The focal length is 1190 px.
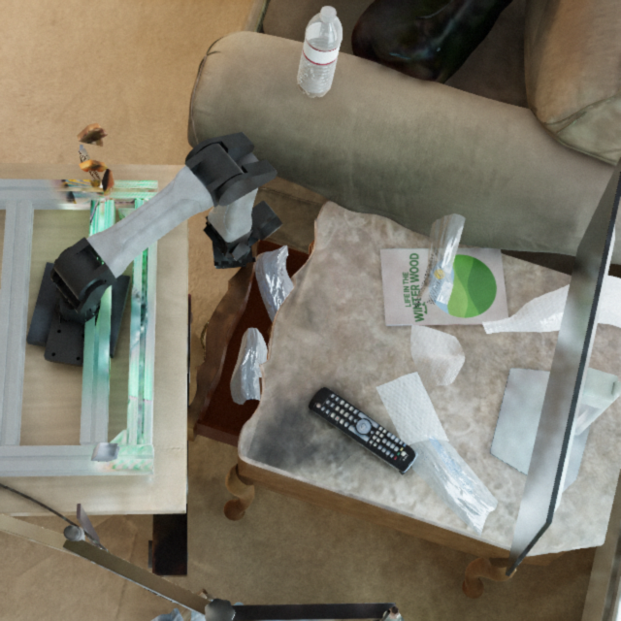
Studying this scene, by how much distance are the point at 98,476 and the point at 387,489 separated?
504 millimetres

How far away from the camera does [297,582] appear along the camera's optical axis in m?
2.527

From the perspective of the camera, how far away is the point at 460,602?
8.333 feet

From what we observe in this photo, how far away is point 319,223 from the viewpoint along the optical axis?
2236mm

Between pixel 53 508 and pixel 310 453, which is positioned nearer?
pixel 53 508

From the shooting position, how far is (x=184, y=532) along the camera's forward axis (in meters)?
2.424

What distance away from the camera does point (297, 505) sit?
2.590 meters

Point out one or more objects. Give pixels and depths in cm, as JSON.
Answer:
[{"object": "translucent bubble wrap", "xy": [528, 320], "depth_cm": 215.7}, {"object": "clear plastic wrap", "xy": [406, 393], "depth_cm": 210.5}, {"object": "clear plastic water bottle", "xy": [326, 47], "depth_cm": 204.3}, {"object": "black tv monitor", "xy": [545, 442], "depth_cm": 183.2}, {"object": "clear wrapper", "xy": [436, 287], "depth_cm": 214.7}]

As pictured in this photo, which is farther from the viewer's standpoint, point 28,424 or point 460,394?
point 460,394

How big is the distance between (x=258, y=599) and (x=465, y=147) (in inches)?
41.16

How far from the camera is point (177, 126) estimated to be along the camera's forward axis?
2.922m

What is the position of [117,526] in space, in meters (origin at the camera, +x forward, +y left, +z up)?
(2.540, 0.411, -0.461)

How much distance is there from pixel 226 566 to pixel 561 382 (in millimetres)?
989

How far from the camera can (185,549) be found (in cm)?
241.1

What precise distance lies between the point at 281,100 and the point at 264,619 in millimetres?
1004

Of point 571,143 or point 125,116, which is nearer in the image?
point 571,143

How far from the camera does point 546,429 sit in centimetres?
186.8

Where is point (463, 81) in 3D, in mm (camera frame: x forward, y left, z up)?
(2521, -324, 484)
